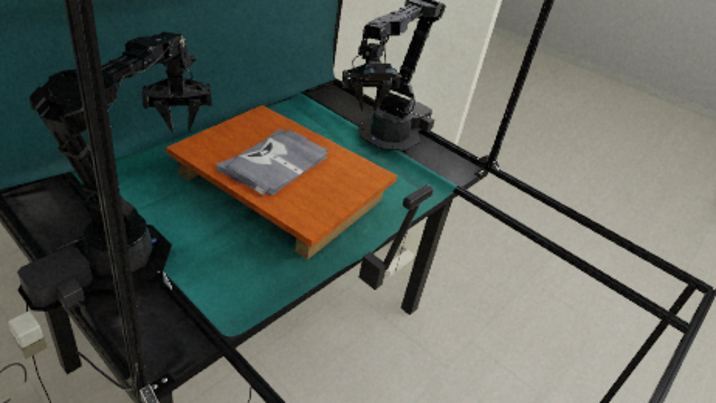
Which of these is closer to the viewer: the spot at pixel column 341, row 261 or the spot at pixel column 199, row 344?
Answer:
The spot at pixel column 199, row 344.
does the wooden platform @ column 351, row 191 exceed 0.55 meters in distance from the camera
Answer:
Yes.
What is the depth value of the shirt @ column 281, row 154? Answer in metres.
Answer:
1.4 meters.
